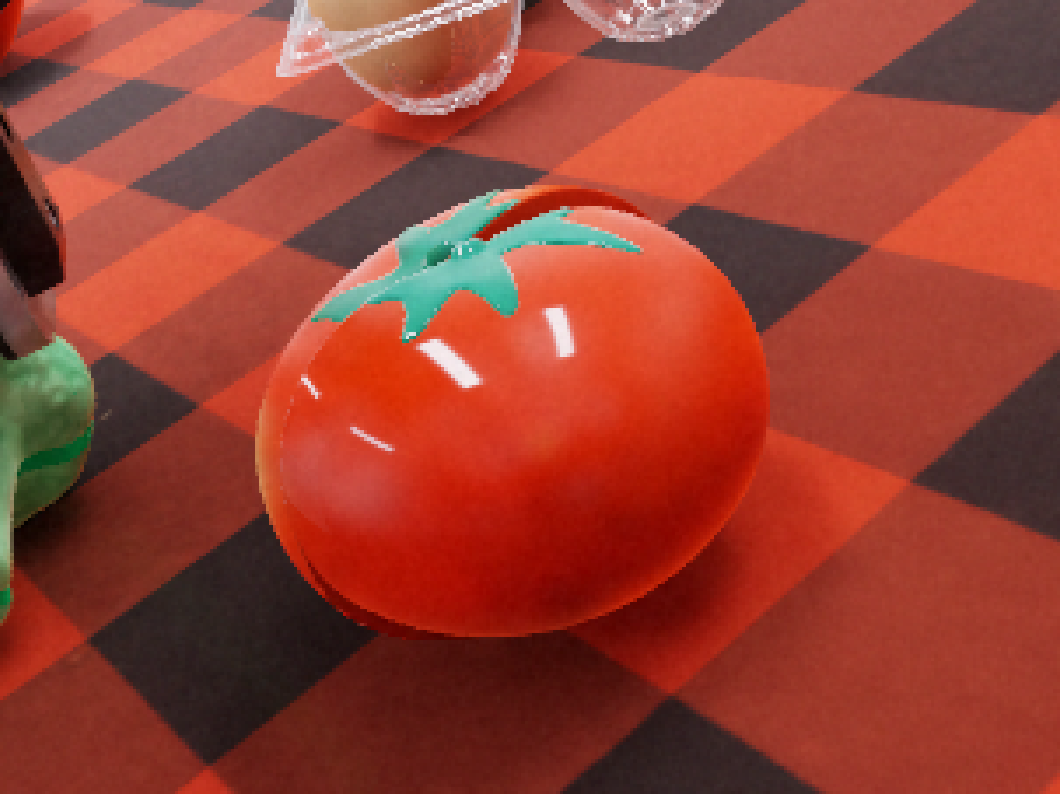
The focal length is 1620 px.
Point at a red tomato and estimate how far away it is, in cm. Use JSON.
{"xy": [449, 410], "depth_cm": 16.1}
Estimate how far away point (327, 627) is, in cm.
20.7
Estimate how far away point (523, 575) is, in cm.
16.2
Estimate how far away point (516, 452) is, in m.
0.159
